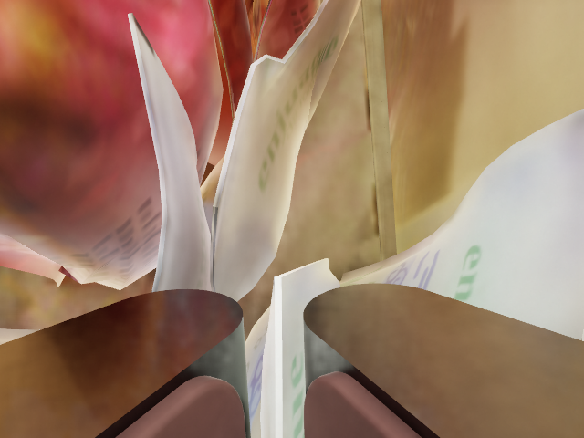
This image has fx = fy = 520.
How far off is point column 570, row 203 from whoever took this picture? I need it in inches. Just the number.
3.9
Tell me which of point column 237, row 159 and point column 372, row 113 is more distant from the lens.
point column 372, row 113
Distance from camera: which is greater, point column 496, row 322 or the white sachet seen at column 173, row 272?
white sachet seen at column 173, row 272
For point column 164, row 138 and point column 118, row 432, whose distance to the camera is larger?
point column 164, row 138
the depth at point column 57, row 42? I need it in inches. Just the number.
3.9
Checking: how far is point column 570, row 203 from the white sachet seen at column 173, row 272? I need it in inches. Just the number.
3.1
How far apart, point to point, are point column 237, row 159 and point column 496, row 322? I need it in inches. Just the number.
2.3
